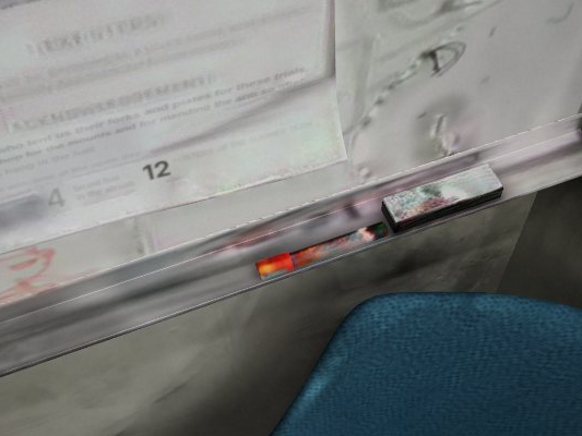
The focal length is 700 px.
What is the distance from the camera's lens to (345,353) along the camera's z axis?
77.4 centimetres

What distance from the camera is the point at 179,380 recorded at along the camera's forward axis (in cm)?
102.5

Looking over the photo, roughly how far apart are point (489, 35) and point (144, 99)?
32.1cm

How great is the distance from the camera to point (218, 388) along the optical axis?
1.099 metres

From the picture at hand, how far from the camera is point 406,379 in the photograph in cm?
81.0

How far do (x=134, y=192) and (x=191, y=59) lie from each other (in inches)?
5.39

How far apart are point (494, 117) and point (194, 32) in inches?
15.03

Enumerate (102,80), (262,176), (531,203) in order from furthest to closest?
(531,203)
(262,176)
(102,80)

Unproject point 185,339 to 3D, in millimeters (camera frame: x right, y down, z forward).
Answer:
(-141, 162, 929)

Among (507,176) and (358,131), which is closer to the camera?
(358,131)

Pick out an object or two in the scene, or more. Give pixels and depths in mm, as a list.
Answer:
- board pen [344,240]: 733 mm
- board rubber [461,186]: 749 mm

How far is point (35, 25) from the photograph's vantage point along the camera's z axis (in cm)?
43.9

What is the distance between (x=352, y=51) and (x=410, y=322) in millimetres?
308

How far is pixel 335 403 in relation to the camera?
0.828 m

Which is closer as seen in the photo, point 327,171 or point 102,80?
point 102,80

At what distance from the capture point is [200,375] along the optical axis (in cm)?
103.6

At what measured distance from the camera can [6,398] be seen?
0.884 m

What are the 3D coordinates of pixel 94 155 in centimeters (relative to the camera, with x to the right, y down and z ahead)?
(-15.3, -4.9, 54.6)
